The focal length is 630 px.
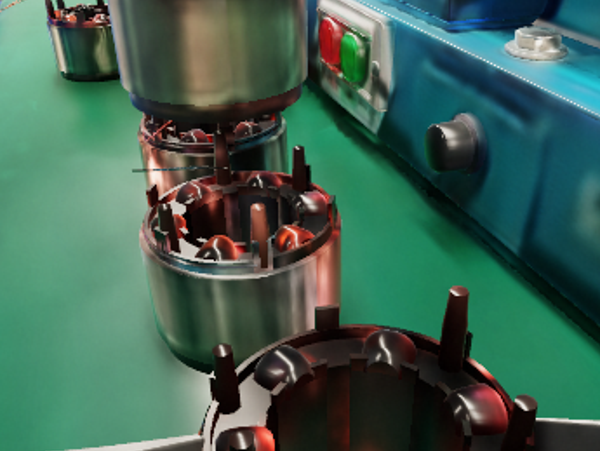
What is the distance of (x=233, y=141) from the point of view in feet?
0.637

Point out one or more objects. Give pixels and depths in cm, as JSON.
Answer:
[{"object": "copper wound stator", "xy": [247, 67], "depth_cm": 14.8}]

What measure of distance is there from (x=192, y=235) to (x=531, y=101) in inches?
3.87

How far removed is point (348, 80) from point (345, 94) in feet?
0.079

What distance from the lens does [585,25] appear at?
20.4 cm

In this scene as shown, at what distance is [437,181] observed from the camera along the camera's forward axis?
22.3cm

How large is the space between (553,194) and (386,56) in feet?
0.334

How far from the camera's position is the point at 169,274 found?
0.141m

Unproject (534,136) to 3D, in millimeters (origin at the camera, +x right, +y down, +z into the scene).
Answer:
(64, -24, 170)

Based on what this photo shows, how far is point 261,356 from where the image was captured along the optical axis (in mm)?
105

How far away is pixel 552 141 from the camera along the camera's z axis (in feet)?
0.538

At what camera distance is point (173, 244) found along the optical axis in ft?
0.460

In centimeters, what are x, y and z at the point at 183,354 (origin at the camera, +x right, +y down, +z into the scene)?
(-2.8, 3.1, 15.2)

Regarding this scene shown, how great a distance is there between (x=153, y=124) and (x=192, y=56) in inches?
2.16

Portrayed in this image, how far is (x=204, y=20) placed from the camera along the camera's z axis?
141 mm
